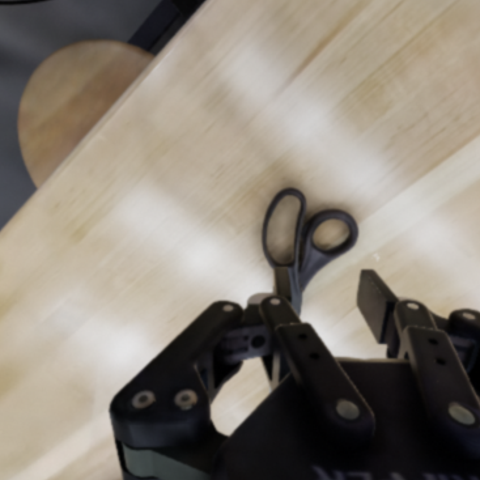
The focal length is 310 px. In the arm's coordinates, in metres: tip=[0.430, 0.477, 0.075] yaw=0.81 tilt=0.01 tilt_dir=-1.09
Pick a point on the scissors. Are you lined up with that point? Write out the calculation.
Scissors: pixel (305, 274)
Going straight down, the gripper lands at: (307, 243)
Offset right in the image ≈ 0.001 m
Offset up in the image ≈ -0.025 m
Image right, in the arm's axes = (cos(yaw), sin(yaw)) = (cos(0.81), sin(0.81)) = (0.689, 0.724)
Image up, in the arm's axes = (-sin(yaw), cos(yaw)) = (-0.724, 0.689)
Move = offset right * image right + offset up * image up = 0.001 * (0.689, 0.724) + (-0.025) * (-0.724, 0.689) = (0.019, -0.017) m
New position = tip + move = (0.430, 0.477) + (0.019, -0.017) = (0.449, 0.460) m
Length of the move = sqrt(0.019^2 + (-0.017)^2) = 0.025 m
Lined up (within 0.02 m)? 0.025 >= 0.02, so no
